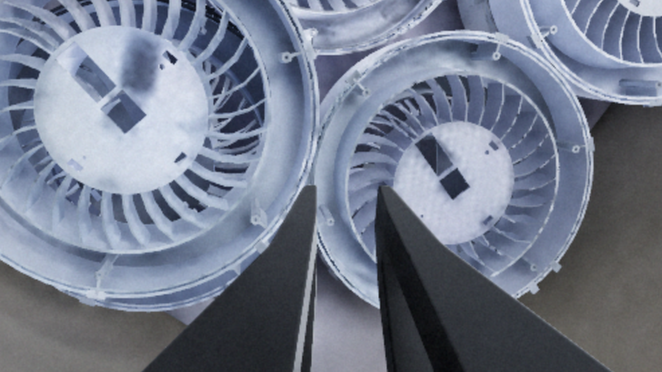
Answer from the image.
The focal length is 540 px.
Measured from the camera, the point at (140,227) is 24.0 cm away.
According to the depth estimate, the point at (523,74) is 31.5 cm from the camera.
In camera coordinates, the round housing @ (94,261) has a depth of 25.5 cm.
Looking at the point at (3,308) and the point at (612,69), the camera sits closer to the point at (3,308).
